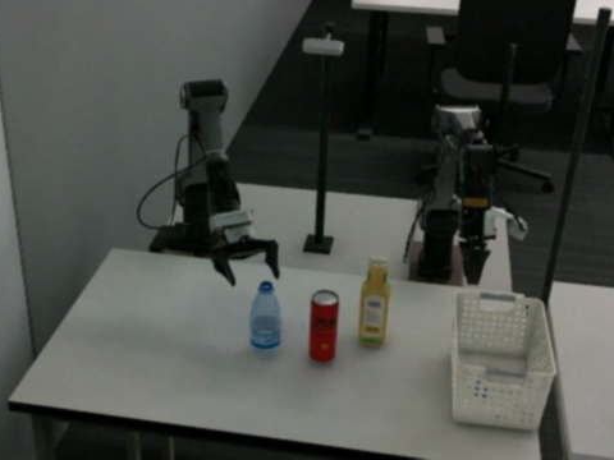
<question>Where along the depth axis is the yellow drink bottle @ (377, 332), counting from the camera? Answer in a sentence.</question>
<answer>It's roughly 6.3 feet from the lens.</answer>
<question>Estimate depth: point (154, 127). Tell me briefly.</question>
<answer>10.9 feet from the camera.</answer>
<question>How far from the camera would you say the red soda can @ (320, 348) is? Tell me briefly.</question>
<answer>About 6.1 feet.</answer>
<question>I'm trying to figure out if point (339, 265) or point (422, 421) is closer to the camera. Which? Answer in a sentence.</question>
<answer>It's point (422, 421).</answer>
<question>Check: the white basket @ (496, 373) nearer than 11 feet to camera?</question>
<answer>Yes.</answer>
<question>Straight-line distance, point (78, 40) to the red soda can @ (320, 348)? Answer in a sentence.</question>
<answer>The distance is about 4.0 feet.</answer>
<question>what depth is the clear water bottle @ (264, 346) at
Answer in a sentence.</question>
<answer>The camera is 6.1 feet from the clear water bottle @ (264, 346).</answer>
